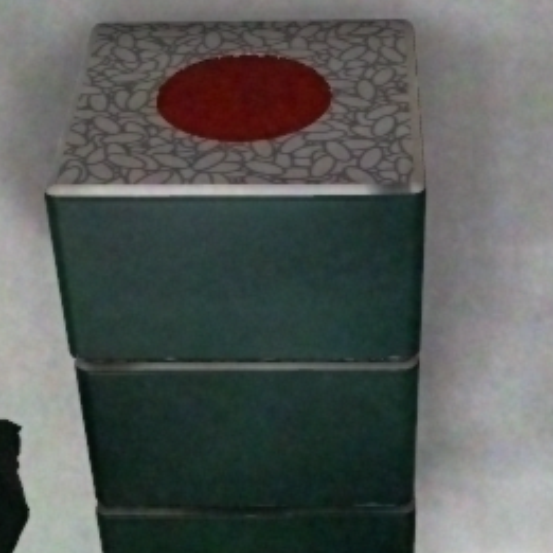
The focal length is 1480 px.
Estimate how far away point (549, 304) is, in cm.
19.8
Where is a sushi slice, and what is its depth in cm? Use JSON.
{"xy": [240, 234], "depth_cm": 14.5}
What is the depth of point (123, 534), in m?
0.172
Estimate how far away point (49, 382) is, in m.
0.206
